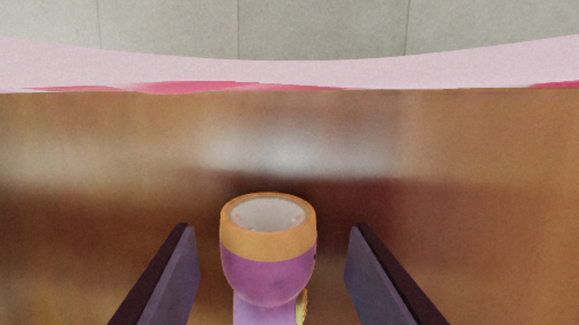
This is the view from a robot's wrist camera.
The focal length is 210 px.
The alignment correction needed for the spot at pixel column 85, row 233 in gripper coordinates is 12.4 cm to the left and 2.9 cm down.
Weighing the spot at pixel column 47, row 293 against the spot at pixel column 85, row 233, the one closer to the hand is the spot at pixel column 85, row 233.
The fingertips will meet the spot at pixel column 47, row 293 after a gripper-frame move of 16.2 cm to the left, 8.0 cm down and 4.2 cm forward.
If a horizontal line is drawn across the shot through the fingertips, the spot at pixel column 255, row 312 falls below it.
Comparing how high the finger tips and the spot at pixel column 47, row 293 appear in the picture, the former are higher.
